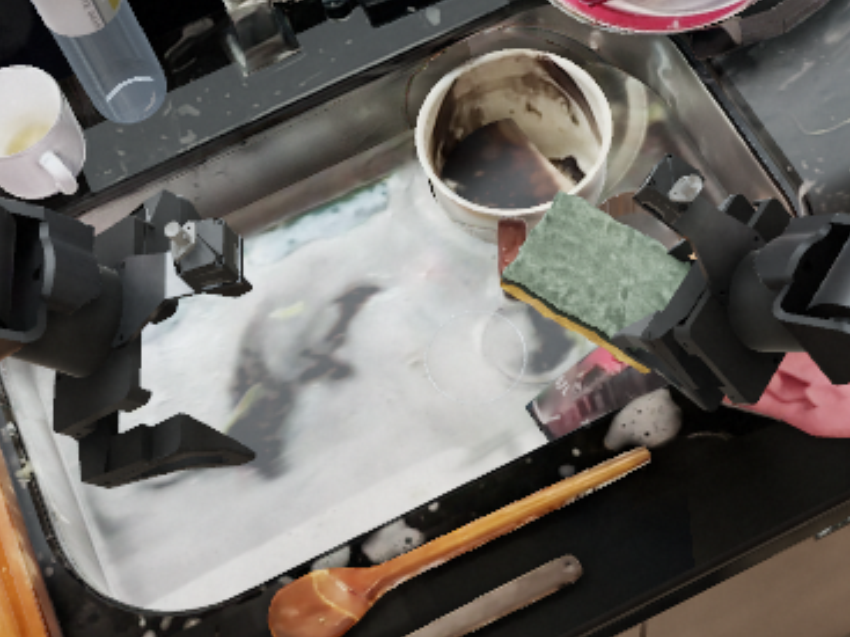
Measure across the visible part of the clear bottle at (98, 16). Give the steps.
Real size: about 5.8 cm
Edge pixels: (55, 38), (128, 2)
Size in pixels = sqrt((128 - 55)^2 + (38 - 2)^2) = 81 px
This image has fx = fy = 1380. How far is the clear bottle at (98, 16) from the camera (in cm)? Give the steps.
Distance from the camera = focal length * real size / size in pixels = 1380 * 5.8 / 81 = 98.8 cm
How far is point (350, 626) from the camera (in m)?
0.882
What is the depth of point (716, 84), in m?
1.060
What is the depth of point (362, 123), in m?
1.140
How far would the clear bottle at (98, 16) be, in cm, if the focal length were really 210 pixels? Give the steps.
Distance from the camera = focal length * real size / size in pixels = 210 * 5.8 / 81 = 15.0 cm
